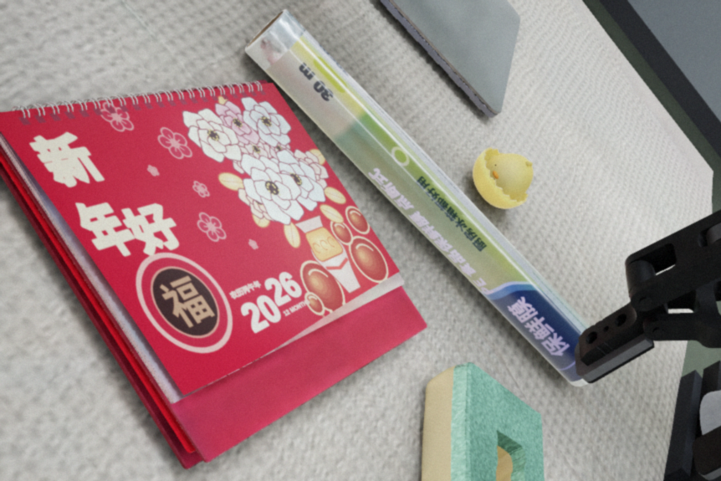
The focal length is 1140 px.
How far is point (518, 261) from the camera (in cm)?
70.9
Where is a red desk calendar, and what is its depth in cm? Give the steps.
Position in the image: (224, 291)
Edges: (120, 95), (310, 399)
Apparent size = sqrt((310 - 120)**2 + (399 - 95)**2) = 358 px
Real size ~ 16.7 cm
Distance = focal length * real size / apparent size = 1140 * 16.7 / 358 = 53.2 cm
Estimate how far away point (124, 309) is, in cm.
46.0
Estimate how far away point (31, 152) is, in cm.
46.8
